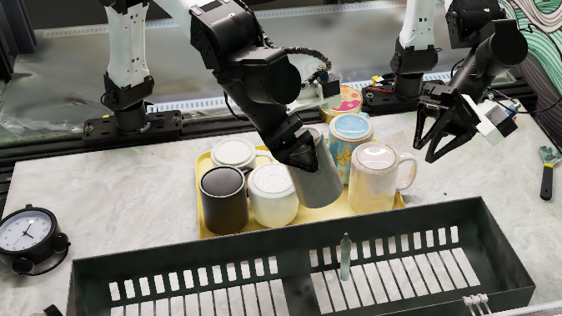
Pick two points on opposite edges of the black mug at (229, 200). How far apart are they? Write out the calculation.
Physical size ≈ 8.1 cm
Edge pixels: (201, 199), (247, 201)
Size in pixels = √((247 - 201)² + (201 - 199)²) = 46 px
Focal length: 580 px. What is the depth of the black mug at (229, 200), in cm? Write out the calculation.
Distance = focal length · physical size / size in pixels = 580 · 8.1 / 46 = 102.1 cm
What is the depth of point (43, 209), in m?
1.007
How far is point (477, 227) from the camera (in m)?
0.607
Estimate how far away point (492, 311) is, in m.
0.518
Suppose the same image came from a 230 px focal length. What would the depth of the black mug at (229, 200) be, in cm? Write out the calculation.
Distance = focal length · physical size / size in pixels = 230 · 8.1 / 46 = 40.5 cm
